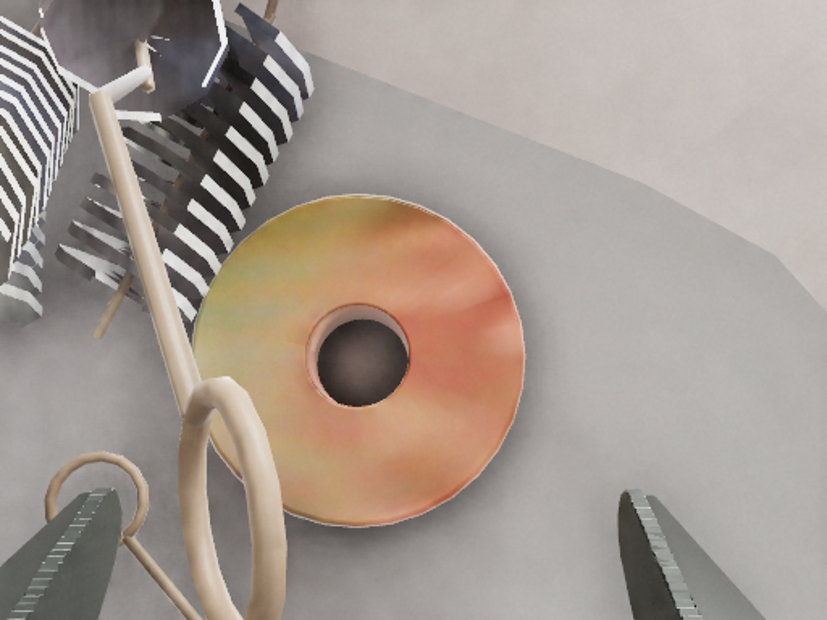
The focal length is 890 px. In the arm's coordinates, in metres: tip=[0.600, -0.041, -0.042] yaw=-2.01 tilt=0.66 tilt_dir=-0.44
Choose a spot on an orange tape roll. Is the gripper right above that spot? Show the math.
Orange tape roll: at (446, 326)
Spot straight below the gripper: (375, 490)
Error right in the picture ≈ 0.009 m
Error up in the picture ≈ 0.022 m
Picture right, in the arm's axes = (cos(yaw), sin(yaw)) = (cos(-2.01), sin(-2.01)) = (-0.425, -0.905)
Picture up, in the arm's axes = (-sin(yaw), cos(yaw)) = (0.905, -0.425)
Move = error right · picture right + error up · picture up = 0.009 · (-0.425, -0.905) + 0.022 · (0.905, -0.425) = (0.016, -0.017) m
Target = tip + move = (0.600, -0.041) + (0.016, -0.017) = (0.616, -0.058) m
Length of the move = √(0.016² + (-0.017)²) = 0.023 m
Lined up (within 0.02 m)? 0.023 ≥ 0.02, so no
